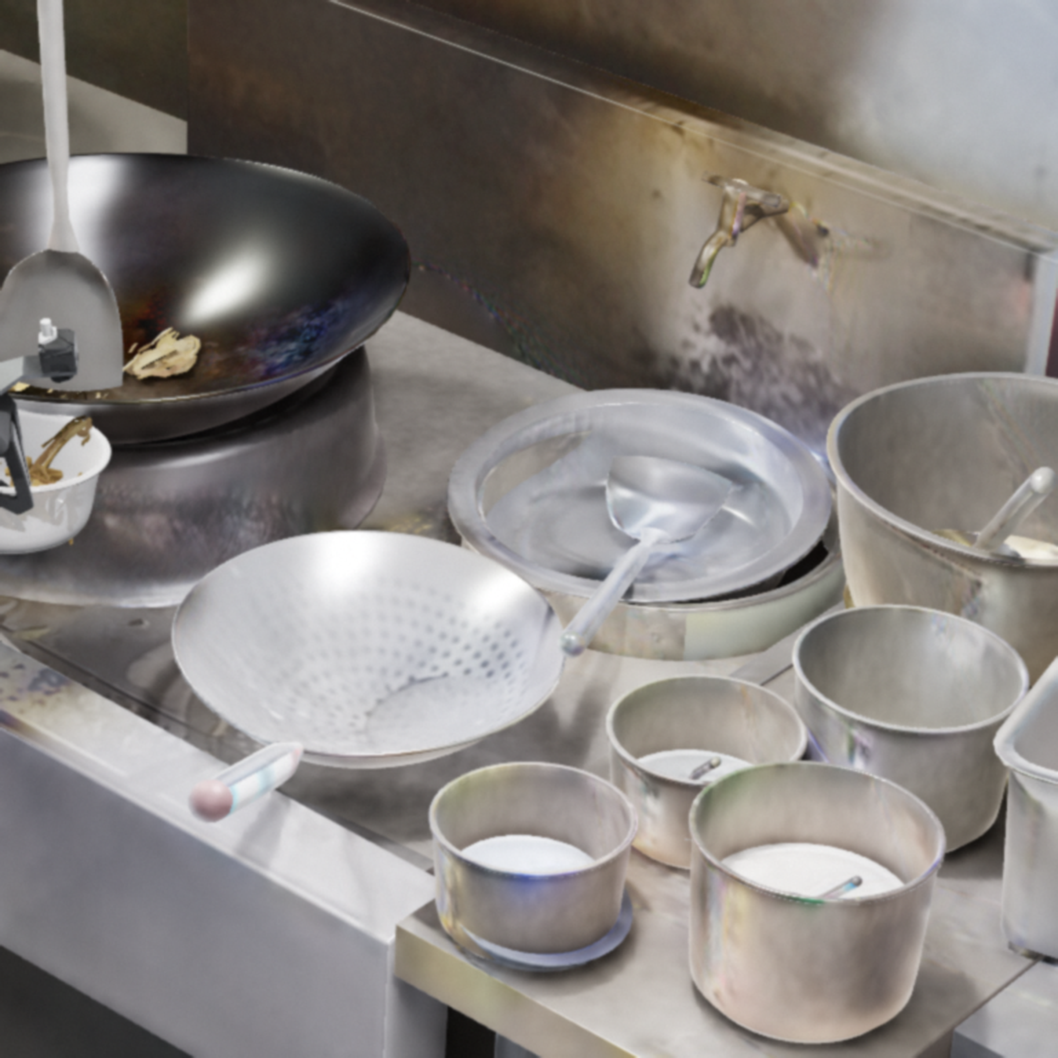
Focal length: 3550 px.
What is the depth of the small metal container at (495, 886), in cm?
227.4
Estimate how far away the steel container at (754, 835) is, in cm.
237.1
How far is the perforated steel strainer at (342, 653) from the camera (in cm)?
267.2
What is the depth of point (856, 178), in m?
2.814
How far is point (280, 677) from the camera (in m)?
2.585
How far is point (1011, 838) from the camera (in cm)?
228.1
